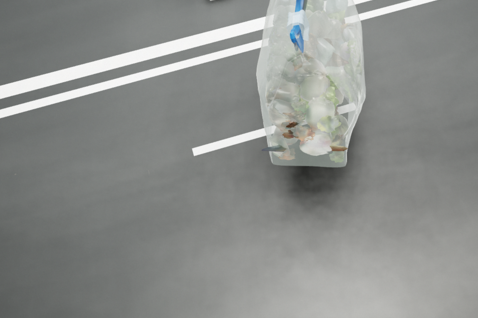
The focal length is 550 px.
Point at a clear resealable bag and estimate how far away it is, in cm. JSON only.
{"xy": [328, 68], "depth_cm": 33.3}
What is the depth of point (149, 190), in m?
0.449
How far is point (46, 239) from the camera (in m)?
0.428
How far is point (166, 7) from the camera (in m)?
0.618
